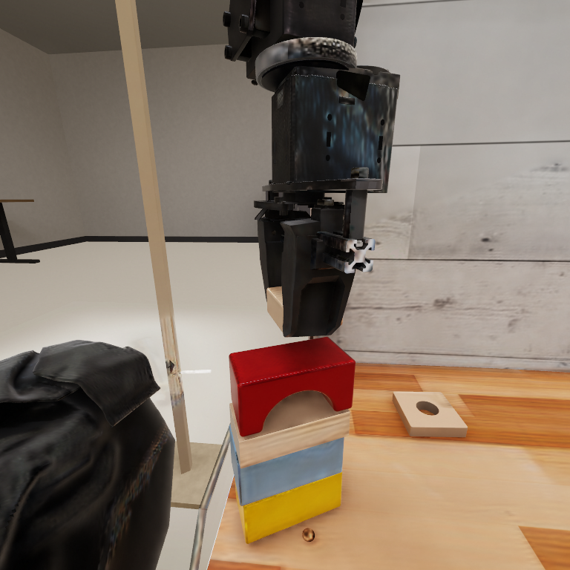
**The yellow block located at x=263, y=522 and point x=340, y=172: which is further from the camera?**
The yellow block located at x=263, y=522.

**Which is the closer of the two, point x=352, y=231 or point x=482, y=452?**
Point x=352, y=231.

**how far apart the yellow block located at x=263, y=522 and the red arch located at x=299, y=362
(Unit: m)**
0.093 meters.

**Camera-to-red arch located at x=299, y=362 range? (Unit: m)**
0.147 meters.

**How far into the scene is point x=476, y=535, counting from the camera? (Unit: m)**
0.164 meters.

